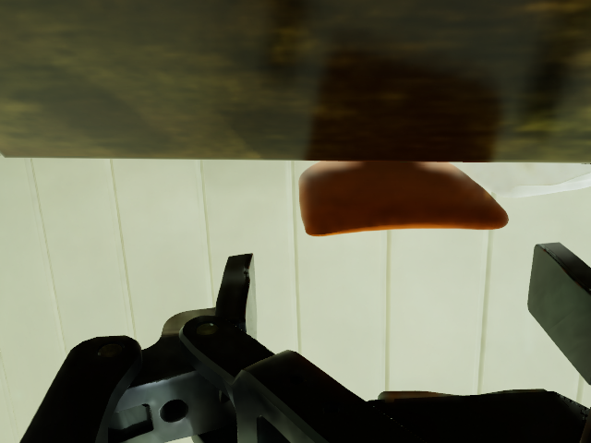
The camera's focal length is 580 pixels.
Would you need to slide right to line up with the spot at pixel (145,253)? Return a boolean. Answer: false
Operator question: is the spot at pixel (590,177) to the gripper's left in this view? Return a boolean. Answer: false
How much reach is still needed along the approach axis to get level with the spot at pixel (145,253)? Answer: 14.0 in
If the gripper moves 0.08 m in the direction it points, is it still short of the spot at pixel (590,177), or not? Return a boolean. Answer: false
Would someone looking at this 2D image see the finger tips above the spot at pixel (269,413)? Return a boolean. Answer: true
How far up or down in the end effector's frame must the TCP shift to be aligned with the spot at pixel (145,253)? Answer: down: 6.0 in
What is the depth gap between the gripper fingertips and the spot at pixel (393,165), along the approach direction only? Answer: 1.0 in
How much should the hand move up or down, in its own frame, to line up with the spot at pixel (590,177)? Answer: up: 0.4 in
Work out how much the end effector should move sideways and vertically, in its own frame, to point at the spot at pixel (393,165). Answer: right: 0.2 in, up: 0.9 in
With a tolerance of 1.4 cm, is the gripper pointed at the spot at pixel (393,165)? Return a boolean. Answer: false
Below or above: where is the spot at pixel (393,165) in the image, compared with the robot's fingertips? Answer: above
